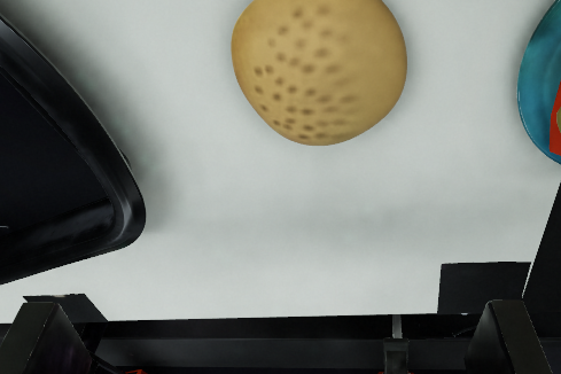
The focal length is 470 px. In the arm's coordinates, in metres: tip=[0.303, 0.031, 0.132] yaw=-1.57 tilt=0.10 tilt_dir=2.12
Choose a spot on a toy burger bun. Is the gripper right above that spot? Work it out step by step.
Toy burger bun: at (295, 44)
Spot straight below the gripper: (311, 82)
Gap right in the image ≈ -0.005 m
Gap up in the image ≈ 0.013 m
Image right, in the arm's axes = (cos(yaw), sin(yaw)) = (cos(-1.57), sin(-1.57)) = (0.001, -1.000)
Image up, in the arm's axes = (-sin(yaw), cos(yaw)) = (1.000, 0.001)
Move = gap right · image right + gap up · image up = -0.005 · (0.001, -1.000) + 0.013 · (1.000, 0.001) = (0.013, 0.005) m
Target = tip + move = (0.303, 0.031) + (0.013, 0.005) = (0.316, 0.036) m
Length of the move = √(0.013² + 0.005²) = 0.014 m
Lined up (within 0.02 m)? 0.014 < 0.02, so yes
